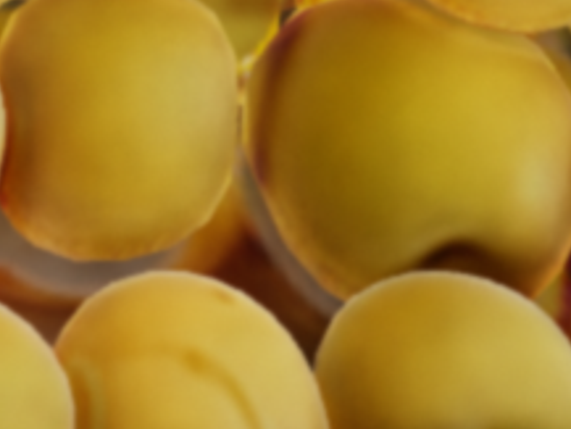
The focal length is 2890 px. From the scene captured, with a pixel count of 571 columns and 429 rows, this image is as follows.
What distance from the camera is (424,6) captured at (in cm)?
38.5

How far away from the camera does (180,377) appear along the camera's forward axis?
334 mm

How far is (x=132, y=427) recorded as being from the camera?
333 millimetres

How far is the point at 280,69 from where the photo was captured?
0.387 m

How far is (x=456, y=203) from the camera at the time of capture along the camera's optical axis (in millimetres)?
374

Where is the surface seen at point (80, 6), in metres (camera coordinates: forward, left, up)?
(0.378, 0.027, 0.027)

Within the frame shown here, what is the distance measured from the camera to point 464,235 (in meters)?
0.376

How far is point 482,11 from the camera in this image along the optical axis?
37.3 centimetres

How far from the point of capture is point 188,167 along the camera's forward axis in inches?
14.87

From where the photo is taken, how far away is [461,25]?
38.3 cm

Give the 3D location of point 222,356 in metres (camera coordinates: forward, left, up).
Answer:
(0.337, 0.007, -0.017)

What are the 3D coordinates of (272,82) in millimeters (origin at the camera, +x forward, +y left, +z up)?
(387, 2, 18)
